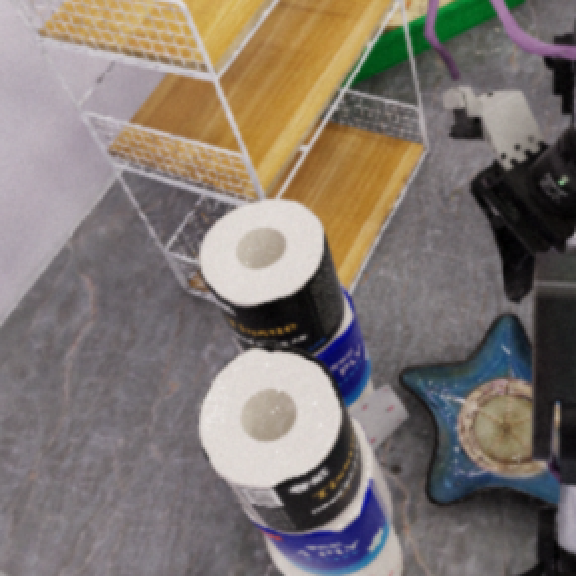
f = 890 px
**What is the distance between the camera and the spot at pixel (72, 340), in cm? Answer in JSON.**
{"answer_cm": 109.7}

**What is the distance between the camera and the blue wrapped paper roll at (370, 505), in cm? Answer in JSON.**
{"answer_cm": 67.6}

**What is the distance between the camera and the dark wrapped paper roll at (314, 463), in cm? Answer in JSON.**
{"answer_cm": 57.9}

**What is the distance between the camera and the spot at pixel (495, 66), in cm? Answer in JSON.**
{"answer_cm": 118.5}

